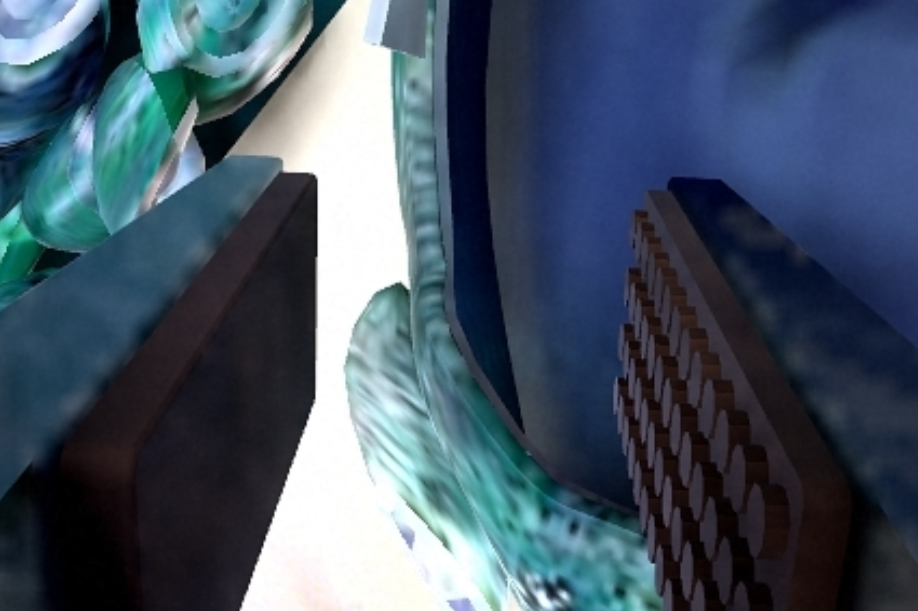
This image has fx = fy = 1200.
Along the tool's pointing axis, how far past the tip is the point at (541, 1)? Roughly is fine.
3 cm

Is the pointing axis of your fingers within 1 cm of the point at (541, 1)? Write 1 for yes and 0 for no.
0

